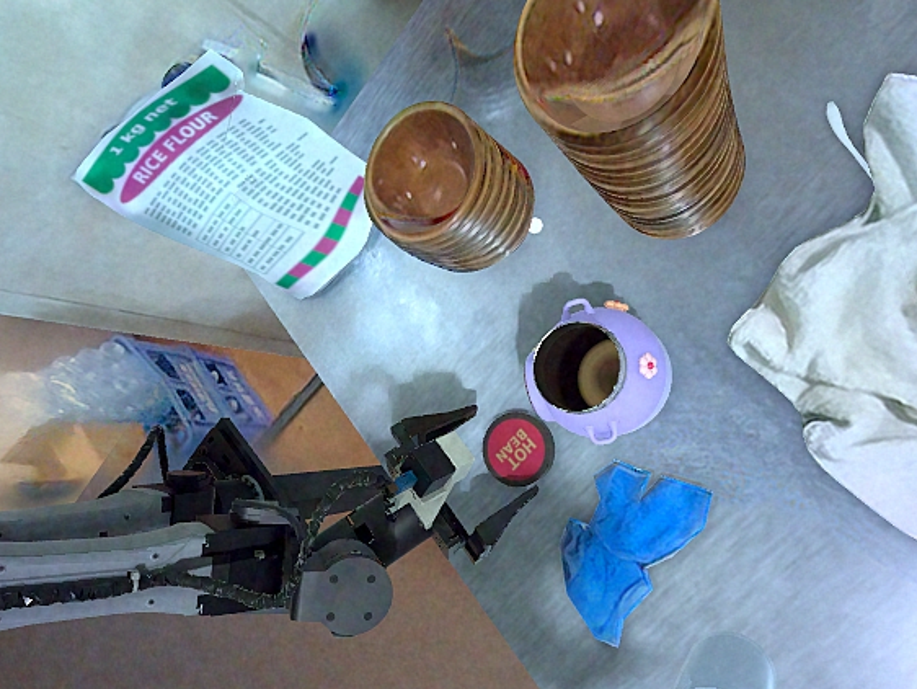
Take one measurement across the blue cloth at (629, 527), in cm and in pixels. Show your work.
True size ≈ 14.5 cm
Endpoints: (574, 604), (667, 476)
Size in pixels = √((667 − 574)² + (604 − 476)²) = 158 px
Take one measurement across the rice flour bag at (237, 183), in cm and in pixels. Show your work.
True size ≈ 16.9 cm
Endpoints: (191, 247), (291, 111)
Size in pixels = √((291 − 191)² + (247 − 111)²) = 169 px
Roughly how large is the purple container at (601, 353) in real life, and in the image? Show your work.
True size ≈ 10.2 cm
Endpoints: (563, 426), (639, 320)
Size in pixels = √((639 − 563)² + (426 − 320)²) = 130 px
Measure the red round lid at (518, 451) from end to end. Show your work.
True size ≈ 6.9 cm
Endpoints: (518, 413), (518, 486)
Size in pixels = 486 − 413 = 73 px
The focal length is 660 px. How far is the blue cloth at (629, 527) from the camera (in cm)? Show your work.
Depth = focal length × true size ÷ size in pixels = 660 × 14.5 ÷ 158 = 60.6 cm
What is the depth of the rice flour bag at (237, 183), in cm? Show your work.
Depth = focal length × true size ÷ size in pixels = 660 × 16.9 ÷ 169 = 66.0 cm
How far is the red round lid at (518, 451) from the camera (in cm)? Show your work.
Depth = focal length × true size ÷ size in pixels = 660 × 6.9 ÷ 73 = 62.4 cm
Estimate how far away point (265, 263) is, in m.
0.698
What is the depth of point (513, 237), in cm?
60.5
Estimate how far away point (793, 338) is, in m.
0.521
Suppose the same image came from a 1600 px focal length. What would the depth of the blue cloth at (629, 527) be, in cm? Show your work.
Depth = focal length × true size ÷ size in pixels = 1600 × 14.5 ÷ 158 = 146.8 cm
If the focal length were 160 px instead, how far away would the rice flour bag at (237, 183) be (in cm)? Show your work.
Depth = focal length × true size ÷ size in pixels = 160 × 16.9 ÷ 169 = 16.0 cm
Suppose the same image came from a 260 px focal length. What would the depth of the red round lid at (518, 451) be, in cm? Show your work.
Depth = focal length × true size ÷ size in pixels = 260 × 6.9 ÷ 73 = 24.6 cm
